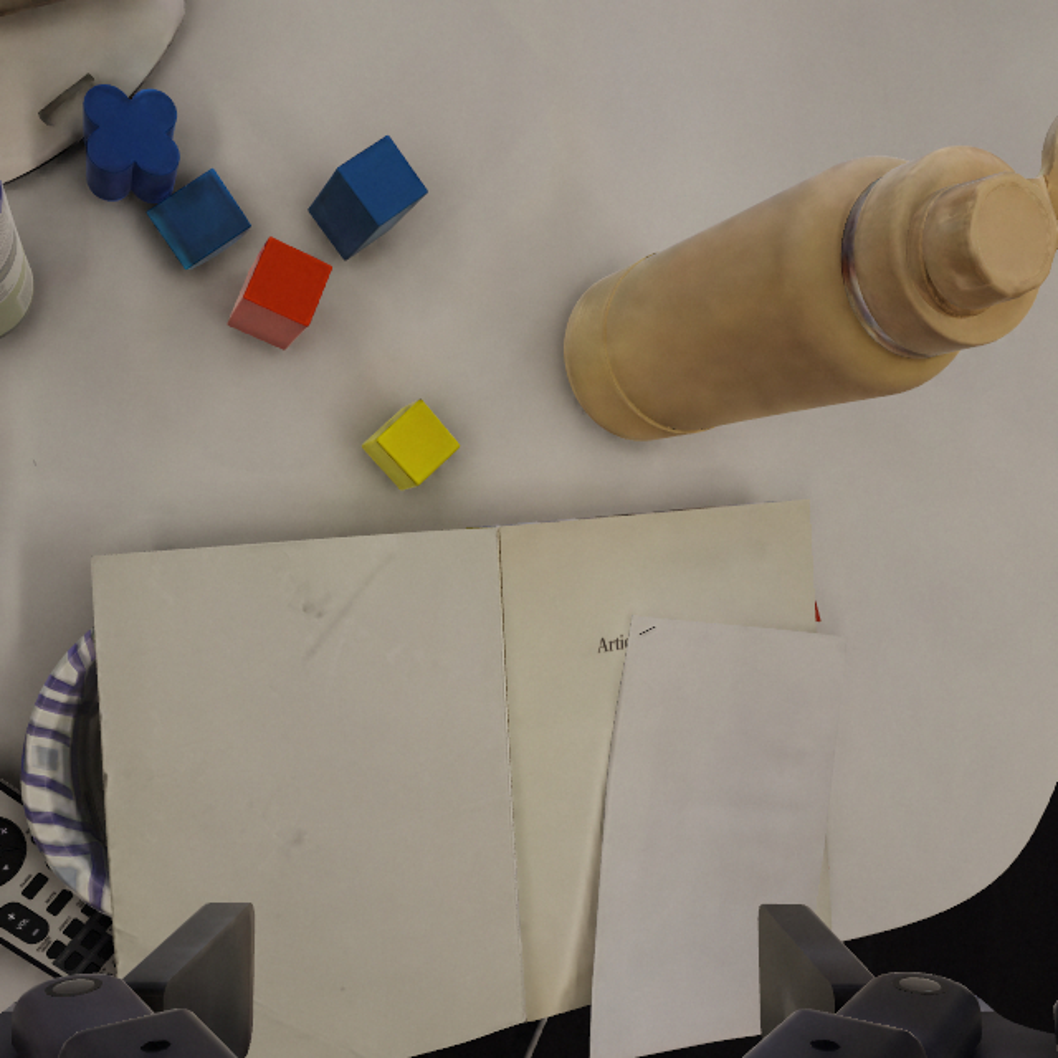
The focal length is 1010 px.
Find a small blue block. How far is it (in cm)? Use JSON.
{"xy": [192, 219], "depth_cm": 44.9}
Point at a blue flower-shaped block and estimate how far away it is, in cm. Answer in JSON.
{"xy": [118, 141], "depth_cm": 41.5}
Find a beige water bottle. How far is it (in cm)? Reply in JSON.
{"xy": [680, 326], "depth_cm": 43.3}
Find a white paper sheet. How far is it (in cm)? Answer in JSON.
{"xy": [708, 795], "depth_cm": 52.4}
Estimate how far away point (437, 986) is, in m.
0.46
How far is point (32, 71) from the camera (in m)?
0.44
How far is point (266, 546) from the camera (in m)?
0.43
